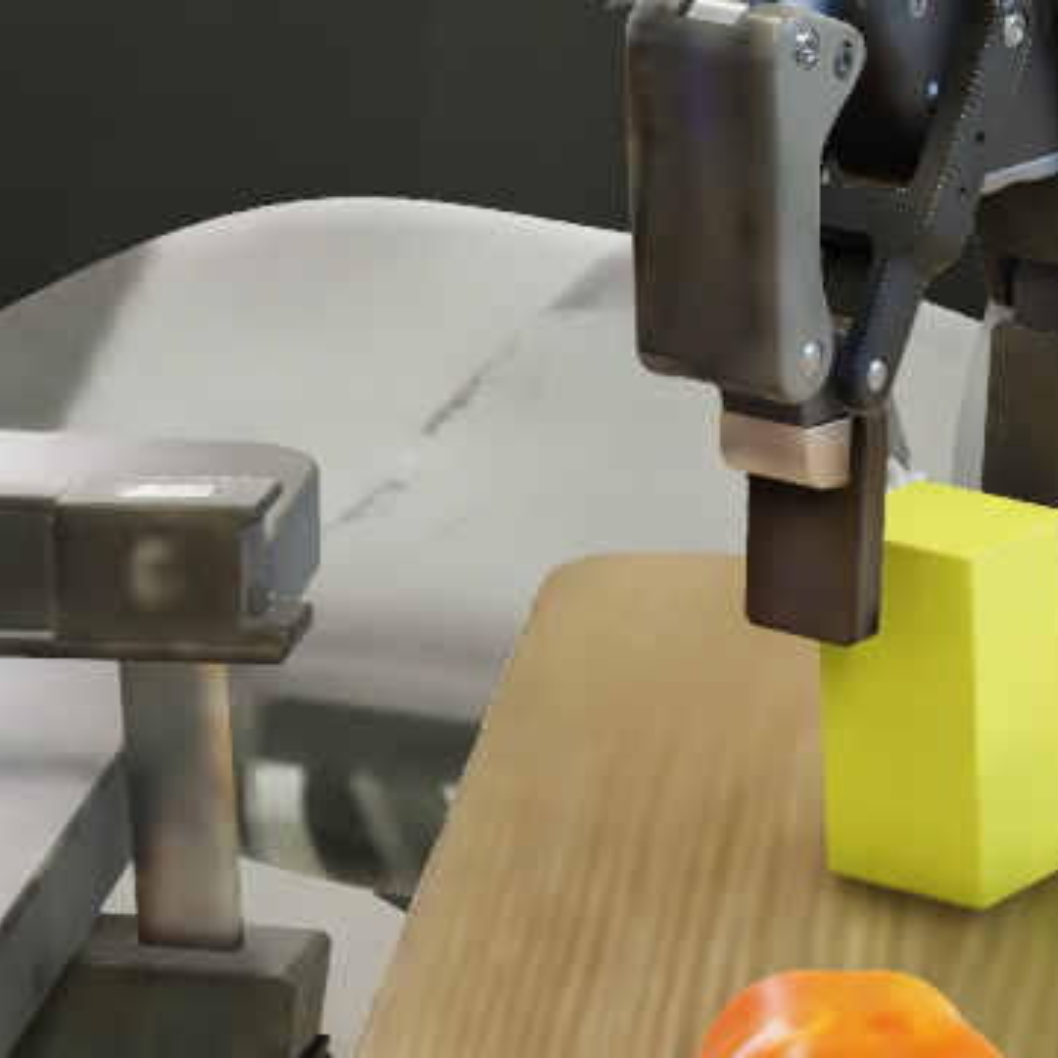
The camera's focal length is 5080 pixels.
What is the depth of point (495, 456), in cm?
174.8
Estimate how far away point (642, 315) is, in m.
0.764
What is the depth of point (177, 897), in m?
0.834
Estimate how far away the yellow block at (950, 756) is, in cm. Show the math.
Actual size: about 6.8 cm
Opposite edges: (944, 485), (954, 904)
Apparent size = sqrt((954 - 944)^2 + (904 - 485)^2) = 419 px
Depth = focal length * actual size / apparent size = 5080 * 6.8 / 419 = 82.4 cm
